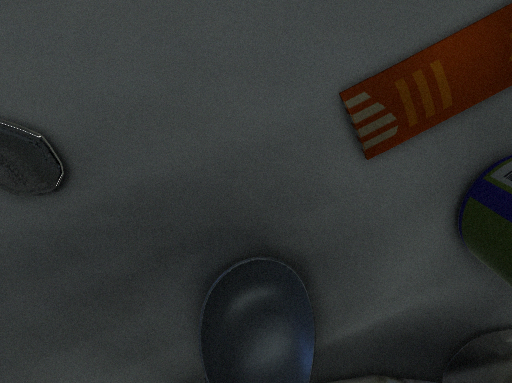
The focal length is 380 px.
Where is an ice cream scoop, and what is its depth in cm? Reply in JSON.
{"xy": [276, 312], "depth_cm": 15.4}
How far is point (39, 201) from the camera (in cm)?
12.9
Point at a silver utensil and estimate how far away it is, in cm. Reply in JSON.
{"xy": [28, 155], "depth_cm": 12.0}
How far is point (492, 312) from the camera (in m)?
0.18
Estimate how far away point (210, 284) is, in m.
0.15
